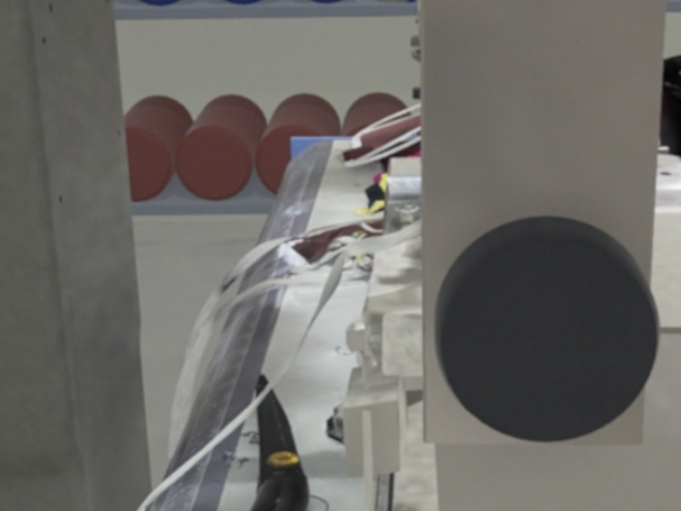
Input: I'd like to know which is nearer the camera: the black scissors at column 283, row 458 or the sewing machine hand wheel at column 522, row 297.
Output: The sewing machine hand wheel
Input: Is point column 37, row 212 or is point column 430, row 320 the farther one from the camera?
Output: Point column 37, row 212
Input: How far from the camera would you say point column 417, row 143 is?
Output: 1258mm
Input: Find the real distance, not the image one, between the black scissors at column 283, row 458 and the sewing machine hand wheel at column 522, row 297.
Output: 268mm
